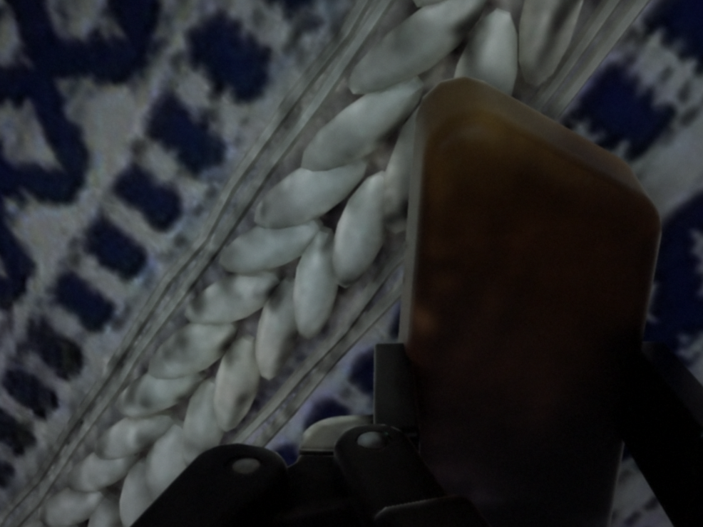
Operator: Please report how much more distance separates the camera from the point at (x=147, y=42) than from the point at (x=440, y=16). Reply in plain English.
Robot: From the camera, the point at (x=147, y=42) is more distant than the point at (x=440, y=16) by 3.2 centimeters.
Operator: checking depth order, the point at (x=564, y=11) or the point at (x=683, y=201) nearer the camera? Reply in plain English.
Robot: In the depth comparison of the point at (x=564, y=11) and the point at (x=683, y=201), the closer one is the point at (x=564, y=11).
Operator: How much distance separates the camera from the point at (x=689, y=102)? Reply in plain English.
Robot: In this image, the depth of the point at (x=689, y=102) is roughly 15.4 centimeters.
